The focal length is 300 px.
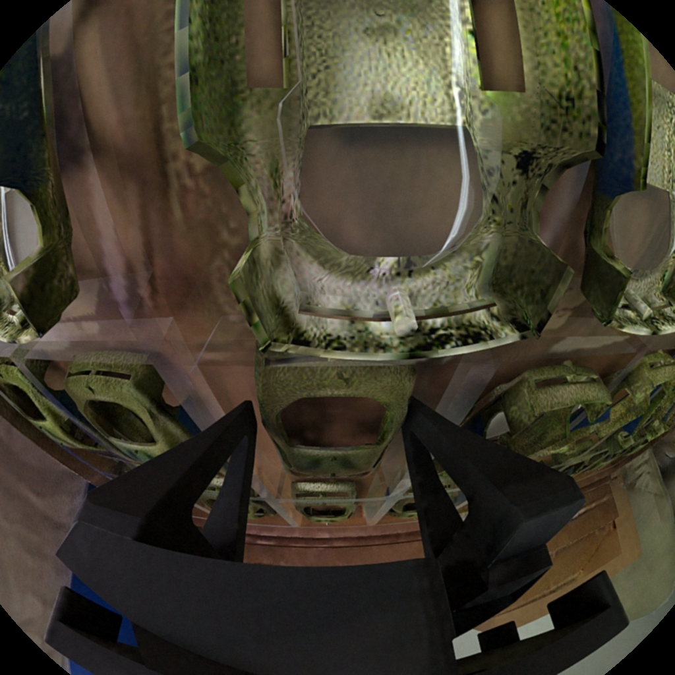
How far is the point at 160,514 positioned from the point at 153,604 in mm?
19

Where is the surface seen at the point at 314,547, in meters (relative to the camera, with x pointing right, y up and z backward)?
(-0.027, -0.240, -0.280)

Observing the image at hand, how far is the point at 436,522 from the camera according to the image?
0.083 meters

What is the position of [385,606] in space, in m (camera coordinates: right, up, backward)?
(0.007, -0.037, -0.029)

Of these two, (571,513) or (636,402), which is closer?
(571,513)

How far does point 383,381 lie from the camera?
0.259 feet

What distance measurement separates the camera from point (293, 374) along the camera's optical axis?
0.077m

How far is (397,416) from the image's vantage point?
3.52 inches

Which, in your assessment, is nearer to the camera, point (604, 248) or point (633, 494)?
point (604, 248)

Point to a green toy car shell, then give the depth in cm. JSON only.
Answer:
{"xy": [514, 399], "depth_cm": 8.5}

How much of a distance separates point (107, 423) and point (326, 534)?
0.266m

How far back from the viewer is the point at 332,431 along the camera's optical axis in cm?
14.4

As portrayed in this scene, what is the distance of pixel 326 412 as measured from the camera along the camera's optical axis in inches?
5.12

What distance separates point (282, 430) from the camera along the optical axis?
9.3 cm

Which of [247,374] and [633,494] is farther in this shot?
[633,494]

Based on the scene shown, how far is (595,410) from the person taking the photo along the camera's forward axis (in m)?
0.087

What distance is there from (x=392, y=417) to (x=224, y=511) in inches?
2.61

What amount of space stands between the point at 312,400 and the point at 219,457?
5.3 cm
